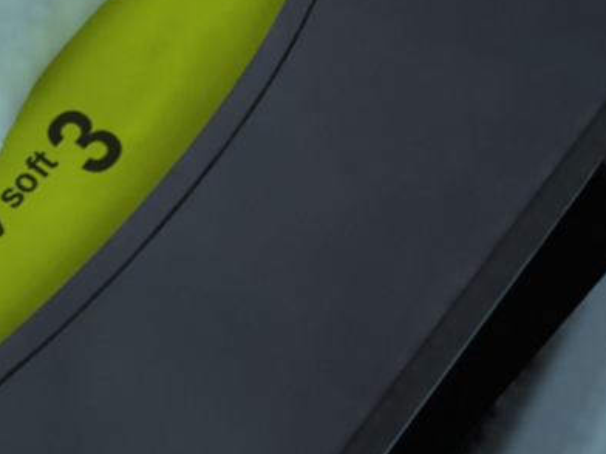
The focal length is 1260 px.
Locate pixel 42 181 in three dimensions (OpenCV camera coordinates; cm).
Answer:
(-3.2, -0.6, 15.6)

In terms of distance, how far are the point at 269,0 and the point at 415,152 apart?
0.031 metres

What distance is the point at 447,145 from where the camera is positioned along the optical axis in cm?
16.0

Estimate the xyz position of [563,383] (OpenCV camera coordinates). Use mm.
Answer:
(28, 17, 134)

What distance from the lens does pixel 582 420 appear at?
109 mm

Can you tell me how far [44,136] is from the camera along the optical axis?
0.518ft

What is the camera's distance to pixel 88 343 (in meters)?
0.145

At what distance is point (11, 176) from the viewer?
155 millimetres

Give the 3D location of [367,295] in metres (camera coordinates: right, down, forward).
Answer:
(0.008, 0.008, 0.151)

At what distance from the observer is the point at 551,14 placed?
16.9 centimetres

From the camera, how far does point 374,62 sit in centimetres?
16.4

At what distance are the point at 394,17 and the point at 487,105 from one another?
0.017 metres

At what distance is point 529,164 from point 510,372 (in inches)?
3.18

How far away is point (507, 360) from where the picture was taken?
0.750 ft

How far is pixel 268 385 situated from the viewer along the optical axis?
145 millimetres
